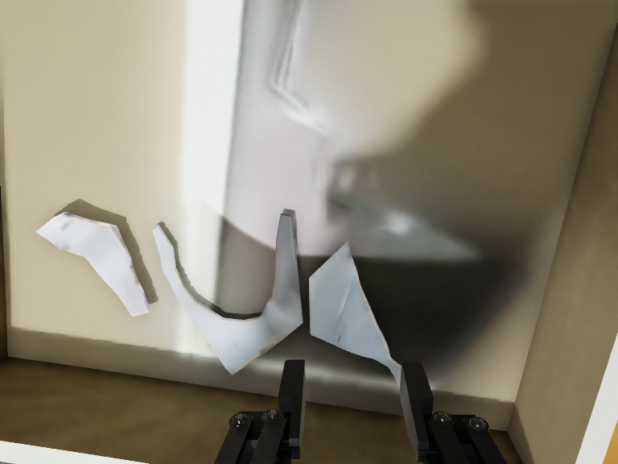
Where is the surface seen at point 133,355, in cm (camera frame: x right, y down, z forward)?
(-10.8, 7.6, 30.3)

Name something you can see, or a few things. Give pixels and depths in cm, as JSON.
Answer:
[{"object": "curved white scrap", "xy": [280, 316], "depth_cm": 28.5}, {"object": "white angular scrap", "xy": [329, 317], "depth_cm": 28.3}, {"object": "white strip", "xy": [111, 257], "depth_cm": 27.5}]

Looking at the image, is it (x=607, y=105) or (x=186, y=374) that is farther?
(x=186, y=374)

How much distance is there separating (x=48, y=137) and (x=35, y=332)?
4.74 inches

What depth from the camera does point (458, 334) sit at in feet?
0.944

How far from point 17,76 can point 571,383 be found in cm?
32.4

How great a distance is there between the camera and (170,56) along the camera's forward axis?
0.255m

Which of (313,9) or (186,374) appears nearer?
(313,9)

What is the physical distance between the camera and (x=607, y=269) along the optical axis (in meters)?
0.221

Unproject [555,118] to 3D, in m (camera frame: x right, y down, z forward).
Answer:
(0.126, -0.058, 0.252)

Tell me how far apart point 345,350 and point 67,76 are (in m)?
0.217

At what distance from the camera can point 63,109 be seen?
265mm

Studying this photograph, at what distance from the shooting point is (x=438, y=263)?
0.908ft

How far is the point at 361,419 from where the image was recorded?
295 mm

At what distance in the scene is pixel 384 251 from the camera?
0.908ft

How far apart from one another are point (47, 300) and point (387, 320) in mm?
204

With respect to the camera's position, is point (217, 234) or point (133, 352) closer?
point (217, 234)

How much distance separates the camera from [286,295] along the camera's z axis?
0.281 metres
